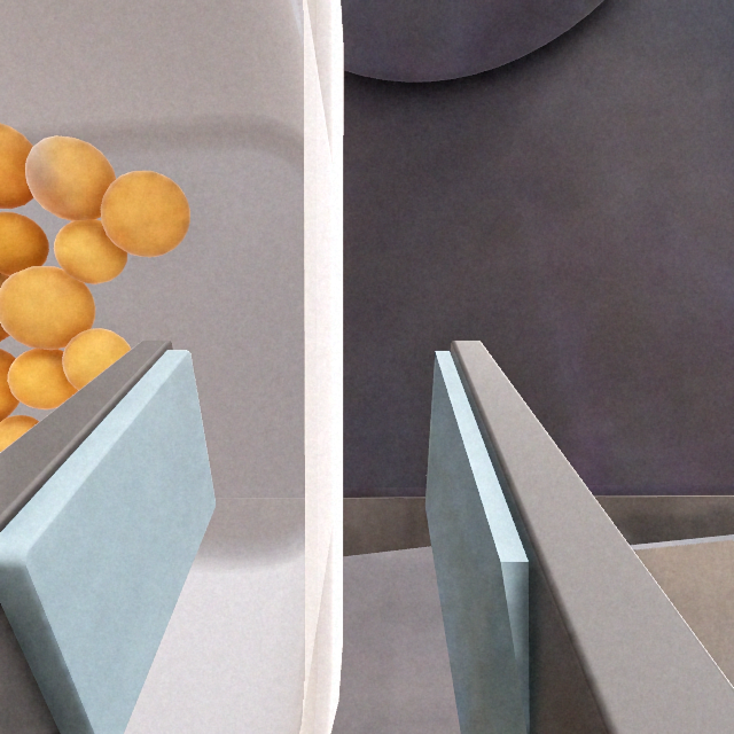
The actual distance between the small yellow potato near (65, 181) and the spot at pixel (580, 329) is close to 0.15 meters.
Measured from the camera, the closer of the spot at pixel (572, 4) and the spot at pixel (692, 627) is the spot at pixel (572, 4).
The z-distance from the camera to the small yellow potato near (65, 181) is 0.14 meters.
